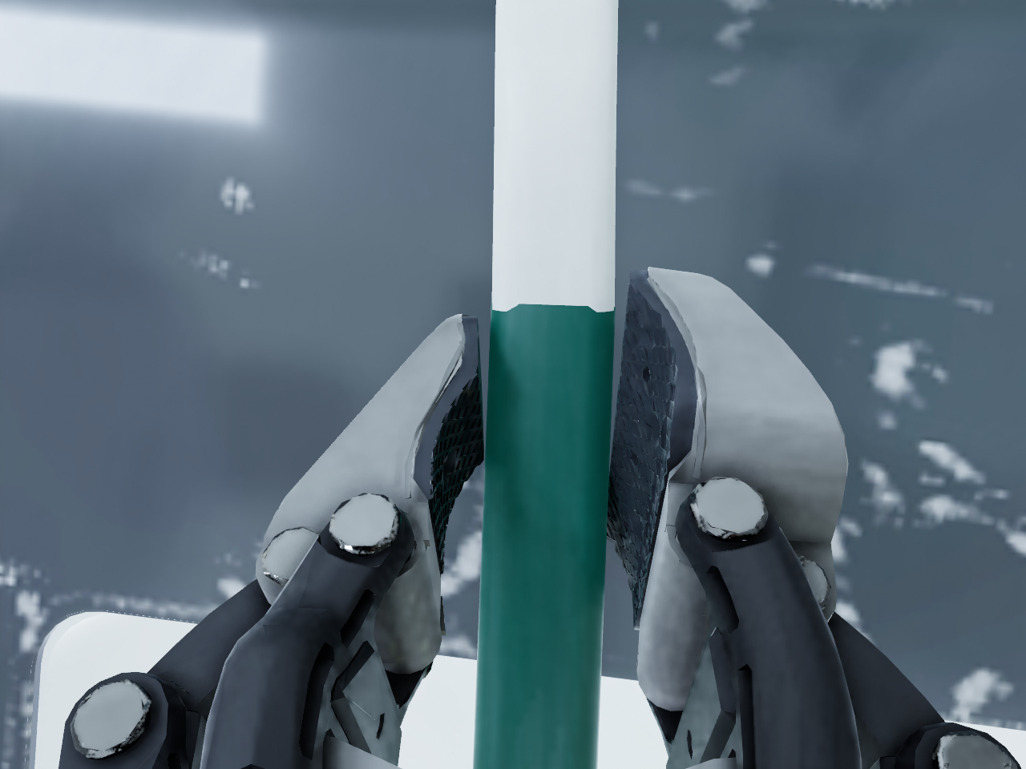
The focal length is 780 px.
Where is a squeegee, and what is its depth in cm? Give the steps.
Location: (545, 296)
Edges: (488, 382), (612, 386)
Size in pixels = √((612 - 488)² + (386 - 382)²) = 124 px
Physical size ≈ 2.0 cm
Distance from the camera = focal length × physical size / size in pixels = 780 × 2.0 / 124 = 12.6 cm
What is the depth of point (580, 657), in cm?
12.7
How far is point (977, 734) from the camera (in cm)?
7.8
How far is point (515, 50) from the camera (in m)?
0.12
